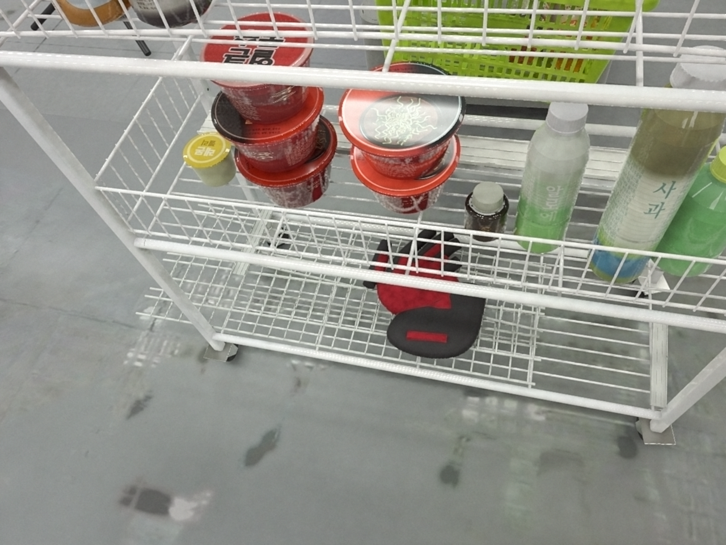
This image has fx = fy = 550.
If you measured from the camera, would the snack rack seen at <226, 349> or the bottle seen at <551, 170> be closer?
The bottle.
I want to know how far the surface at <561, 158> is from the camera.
473 mm.
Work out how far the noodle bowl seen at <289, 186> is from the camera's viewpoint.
608 mm.
